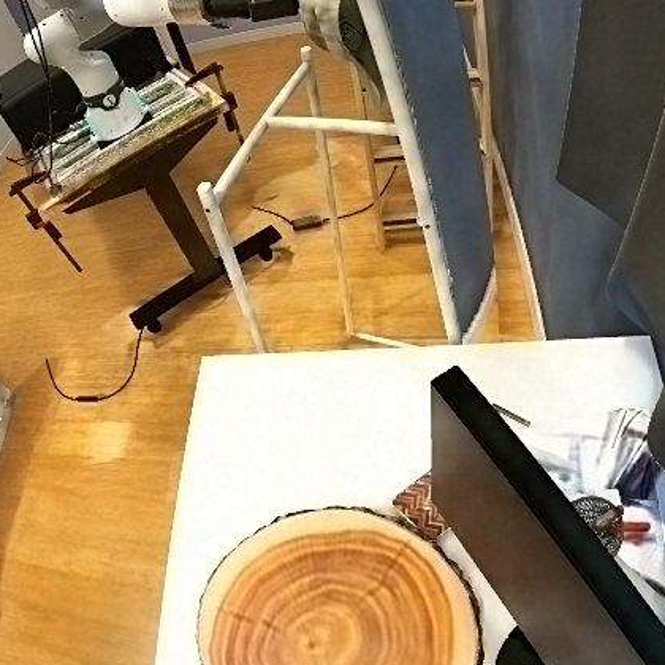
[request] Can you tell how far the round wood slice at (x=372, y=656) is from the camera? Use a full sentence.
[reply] From the viewpoint of this photo, the round wood slice at (x=372, y=656) is 52.6 cm away.
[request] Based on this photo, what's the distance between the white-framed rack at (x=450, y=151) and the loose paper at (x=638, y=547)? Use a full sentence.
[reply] The distance of the white-framed rack at (x=450, y=151) from the loose paper at (x=638, y=547) is about 59.9 cm.
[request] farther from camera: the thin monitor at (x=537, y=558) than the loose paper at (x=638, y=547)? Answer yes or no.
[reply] No
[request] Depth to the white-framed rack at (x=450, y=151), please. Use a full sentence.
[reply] In this image, the depth of the white-framed rack at (x=450, y=151) is roughly 67.8 cm.
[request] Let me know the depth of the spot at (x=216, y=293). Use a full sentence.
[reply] The distance between the lens and the spot at (x=216, y=293) is 193.1 cm.
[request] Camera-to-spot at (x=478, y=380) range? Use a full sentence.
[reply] From where the picture was taken, the spot at (x=478, y=380) is about 76.5 cm away.
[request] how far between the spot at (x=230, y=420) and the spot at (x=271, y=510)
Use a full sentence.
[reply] The direct distance between the spot at (x=230, y=420) and the spot at (x=271, y=510) works out to 16.4 cm.
